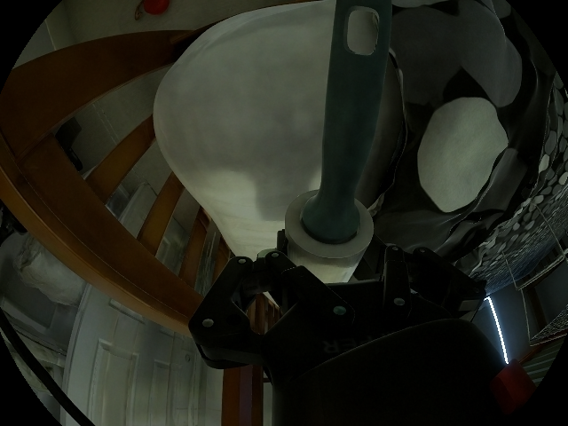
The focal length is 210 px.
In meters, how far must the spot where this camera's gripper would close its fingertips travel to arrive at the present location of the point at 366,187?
0.14

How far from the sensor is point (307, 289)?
0.270ft

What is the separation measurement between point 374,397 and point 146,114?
1239 mm

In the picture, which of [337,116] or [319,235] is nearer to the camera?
[337,116]

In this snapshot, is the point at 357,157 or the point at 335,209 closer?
the point at 357,157

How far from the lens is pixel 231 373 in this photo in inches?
13.86

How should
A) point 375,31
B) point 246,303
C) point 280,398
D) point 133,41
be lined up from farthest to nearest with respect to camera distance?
point 133,41, point 375,31, point 246,303, point 280,398

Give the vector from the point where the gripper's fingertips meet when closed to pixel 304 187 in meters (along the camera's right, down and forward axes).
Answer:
(-0.006, -0.052, 0.095)

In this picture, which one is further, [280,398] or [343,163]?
[343,163]

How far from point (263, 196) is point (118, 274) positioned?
0.20 m

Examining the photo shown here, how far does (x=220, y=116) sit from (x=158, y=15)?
36.87 inches

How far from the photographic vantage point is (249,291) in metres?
0.11

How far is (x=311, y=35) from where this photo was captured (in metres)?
0.16

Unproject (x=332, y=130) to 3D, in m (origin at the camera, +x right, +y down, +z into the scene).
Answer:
(0.022, -0.037, 0.089)

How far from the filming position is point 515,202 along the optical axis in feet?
0.52

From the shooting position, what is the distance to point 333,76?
7.2 centimetres

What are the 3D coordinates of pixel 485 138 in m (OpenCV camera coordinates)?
(0.194, -0.072, 0.130)

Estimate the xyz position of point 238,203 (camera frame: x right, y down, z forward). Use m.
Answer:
(-0.062, -0.013, 0.285)

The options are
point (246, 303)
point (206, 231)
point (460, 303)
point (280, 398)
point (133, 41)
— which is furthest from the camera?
point (206, 231)

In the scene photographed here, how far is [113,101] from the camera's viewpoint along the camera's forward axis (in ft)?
2.52

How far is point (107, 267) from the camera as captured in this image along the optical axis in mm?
139

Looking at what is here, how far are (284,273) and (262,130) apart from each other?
167mm

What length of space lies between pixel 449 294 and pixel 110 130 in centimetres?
146.6

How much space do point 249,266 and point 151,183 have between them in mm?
1397

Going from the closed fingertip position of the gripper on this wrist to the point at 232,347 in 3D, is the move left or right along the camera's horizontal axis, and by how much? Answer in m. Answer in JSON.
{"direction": "left", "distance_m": 0.051}

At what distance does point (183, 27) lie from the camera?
1.908 feet

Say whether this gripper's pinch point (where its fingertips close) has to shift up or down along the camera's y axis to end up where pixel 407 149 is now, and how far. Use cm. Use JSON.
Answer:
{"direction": "up", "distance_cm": 7.8}
